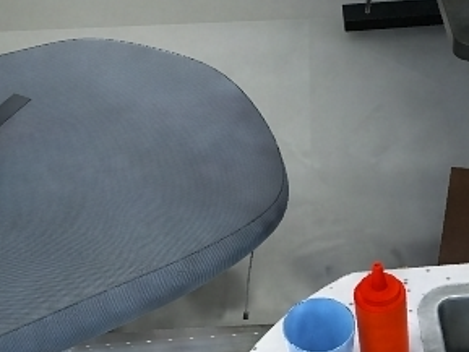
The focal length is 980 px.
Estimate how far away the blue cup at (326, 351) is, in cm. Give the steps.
Real size ≈ 4.4 cm
Edges: (287, 351), (353, 351)
Apparent size = 353 - 287 = 66 px
Depth = focal length × real size / apparent size = 980 × 4.4 / 66 = 65.3 cm
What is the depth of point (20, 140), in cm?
107.8
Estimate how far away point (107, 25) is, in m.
2.081
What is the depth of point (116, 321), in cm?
91.2
